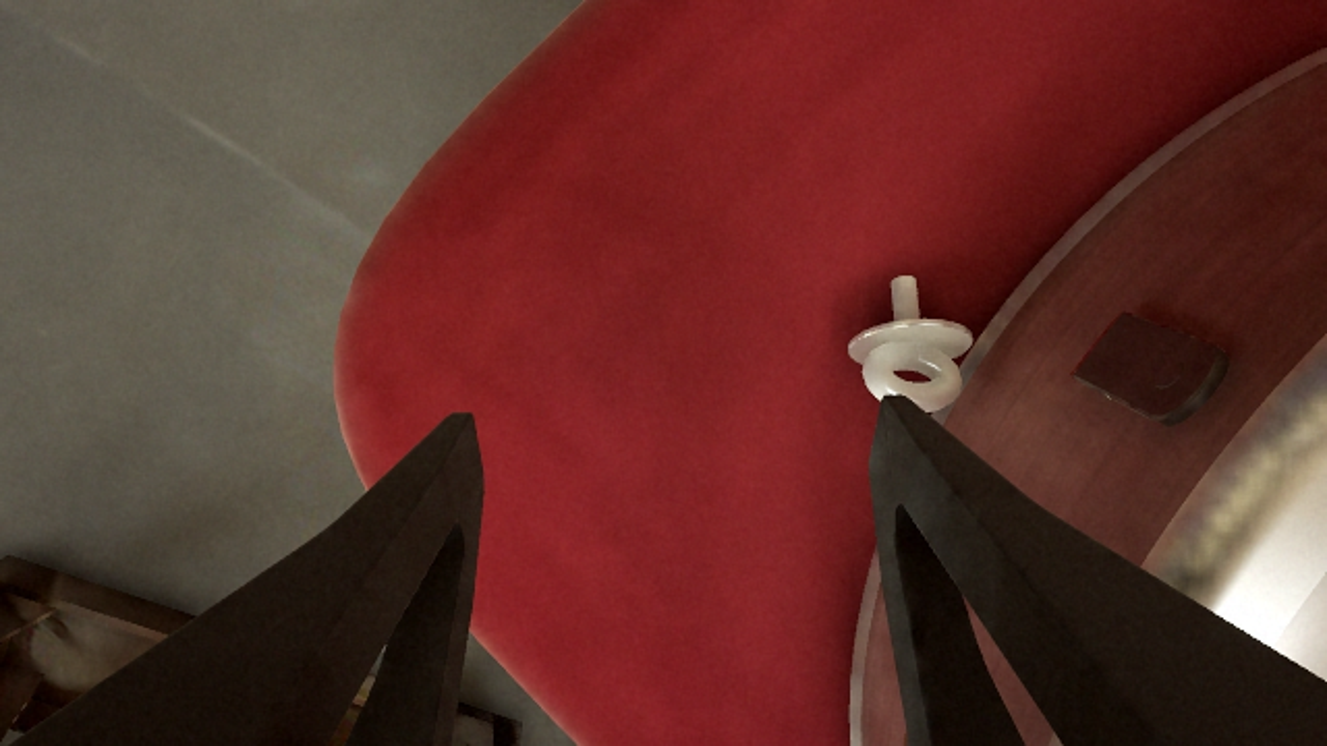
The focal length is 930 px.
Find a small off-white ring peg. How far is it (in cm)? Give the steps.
Position in the image: (938, 336)
Edge pixels: (873, 394), (942, 319)
Size in the image = sqrt((942 - 873)^2 + (394 - 319)^2) = 102 px
Real size: about 2.2 cm
Depth = focal length * real size / size in the image = 930 * 2.2 / 102 = 20.1 cm
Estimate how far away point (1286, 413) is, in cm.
13.6
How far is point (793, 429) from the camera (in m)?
0.227
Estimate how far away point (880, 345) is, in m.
0.208
